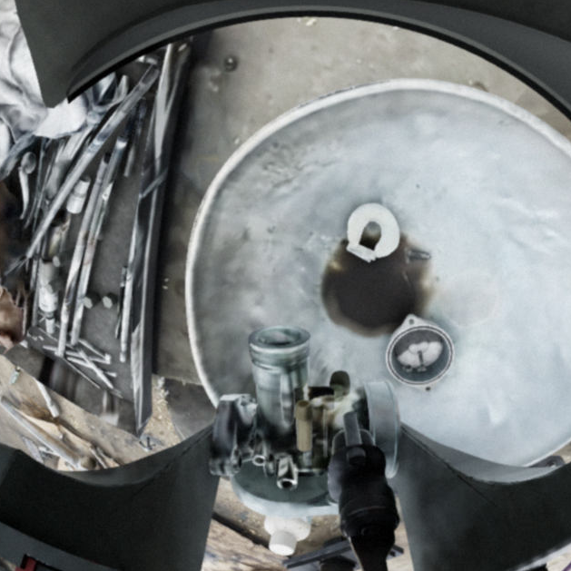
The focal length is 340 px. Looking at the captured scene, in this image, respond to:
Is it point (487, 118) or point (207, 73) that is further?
point (207, 73)

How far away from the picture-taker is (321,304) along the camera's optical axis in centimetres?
27.4

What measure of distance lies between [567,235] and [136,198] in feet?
1.122

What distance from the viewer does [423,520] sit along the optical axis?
0.086m

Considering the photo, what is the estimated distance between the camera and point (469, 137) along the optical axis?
6.59 inches

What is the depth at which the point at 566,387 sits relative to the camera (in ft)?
0.614

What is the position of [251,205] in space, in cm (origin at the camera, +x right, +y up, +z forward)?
(-2.1, 4.9, 20.7)

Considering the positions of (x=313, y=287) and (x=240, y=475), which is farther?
(x=313, y=287)

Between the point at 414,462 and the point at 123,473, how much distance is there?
9.1 centimetres

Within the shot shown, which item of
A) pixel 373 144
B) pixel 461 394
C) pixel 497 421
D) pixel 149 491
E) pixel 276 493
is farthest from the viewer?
pixel 461 394

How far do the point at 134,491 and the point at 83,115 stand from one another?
0.267m

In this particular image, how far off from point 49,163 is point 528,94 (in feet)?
1.443

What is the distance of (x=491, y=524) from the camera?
0.050 m

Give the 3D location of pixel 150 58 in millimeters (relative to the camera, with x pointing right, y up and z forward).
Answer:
(-113, 187, 225)

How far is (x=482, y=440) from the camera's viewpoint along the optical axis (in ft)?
0.731

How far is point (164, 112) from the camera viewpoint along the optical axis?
225mm

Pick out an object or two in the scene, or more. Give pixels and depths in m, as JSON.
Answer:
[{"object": "white carburetor float", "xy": [379, 211], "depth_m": 0.234}, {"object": "carburetor float bowl", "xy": [428, 353], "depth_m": 0.268}]

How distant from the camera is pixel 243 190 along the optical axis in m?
0.190
